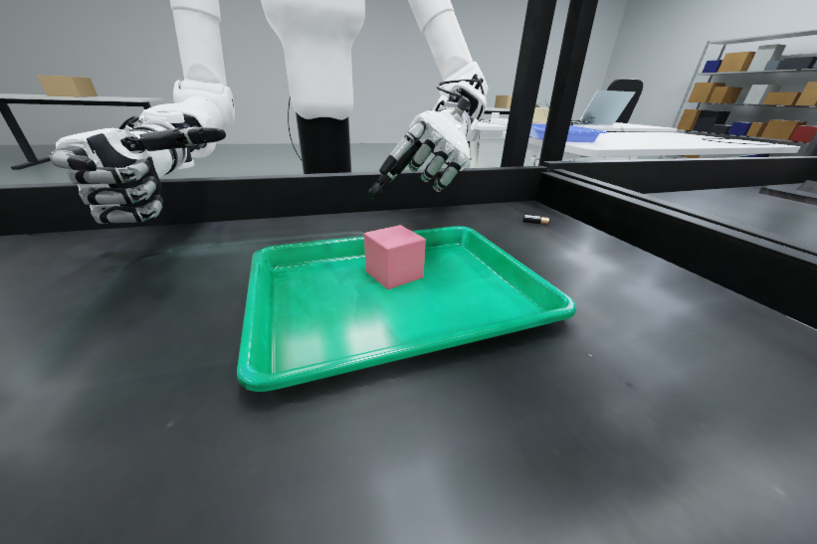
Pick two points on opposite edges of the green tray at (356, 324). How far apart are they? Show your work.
Physical size ≈ 34.1 cm
Edges: (242, 325), (515, 259)
Size in pixels = sqrt((515 - 242)^2 + (325 - 259)^2) = 281 px
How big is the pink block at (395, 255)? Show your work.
Physical size ≈ 8.3 cm
Edges: (394, 226), (397, 286)
Size in pixels = sqrt((397 - 394)^2 + (286 - 226)^2) = 60 px
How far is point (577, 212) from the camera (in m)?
0.672
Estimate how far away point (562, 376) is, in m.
0.290
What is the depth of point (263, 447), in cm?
22.3
